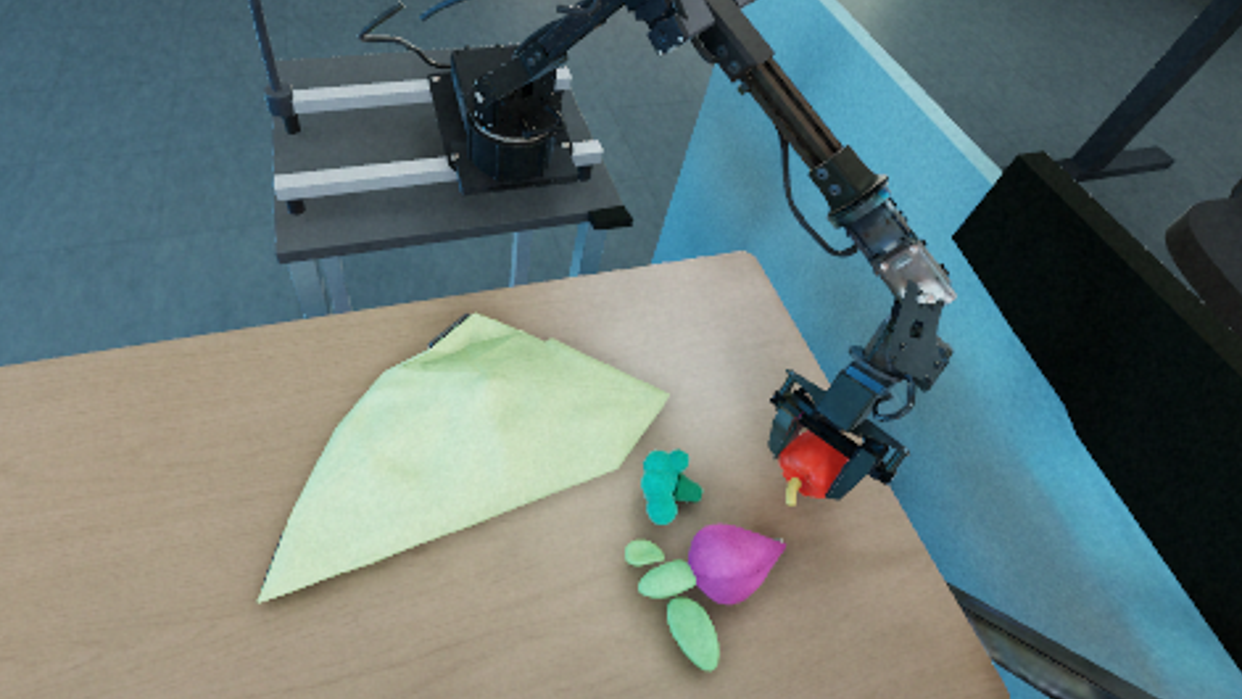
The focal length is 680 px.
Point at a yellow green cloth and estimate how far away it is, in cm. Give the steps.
Location: (407, 465)
Edge pixels: (410, 359), (474, 524)
Size in pixels = √((474 - 410)² + (524 - 359)²) = 177 px
True size ≈ 15.1 cm
Depth = focal length · true size / size in pixels = 680 · 15.1 / 177 = 58.0 cm
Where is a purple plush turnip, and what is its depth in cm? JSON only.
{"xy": [721, 565], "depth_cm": 48.6}
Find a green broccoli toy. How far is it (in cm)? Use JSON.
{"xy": [671, 465], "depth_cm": 54.1}
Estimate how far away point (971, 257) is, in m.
0.673
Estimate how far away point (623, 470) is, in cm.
56.9
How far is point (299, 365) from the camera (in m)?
0.603
